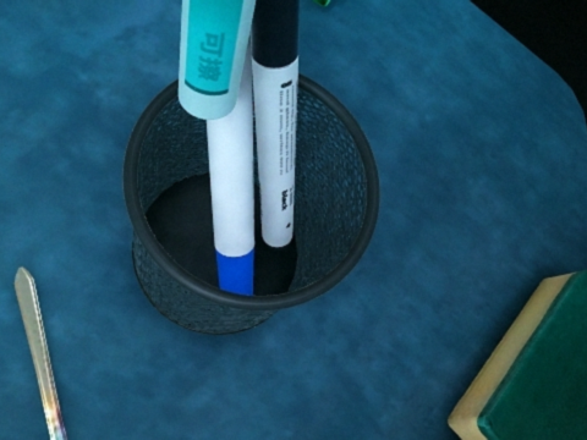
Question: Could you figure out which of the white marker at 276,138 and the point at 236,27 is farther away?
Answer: the white marker at 276,138

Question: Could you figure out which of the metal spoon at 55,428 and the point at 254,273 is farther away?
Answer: the point at 254,273

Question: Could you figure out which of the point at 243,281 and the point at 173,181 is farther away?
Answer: the point at 173,181

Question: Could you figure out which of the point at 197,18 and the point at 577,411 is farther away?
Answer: the point at 577,411

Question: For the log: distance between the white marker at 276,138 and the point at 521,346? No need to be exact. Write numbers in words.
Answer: sixteen centimetres

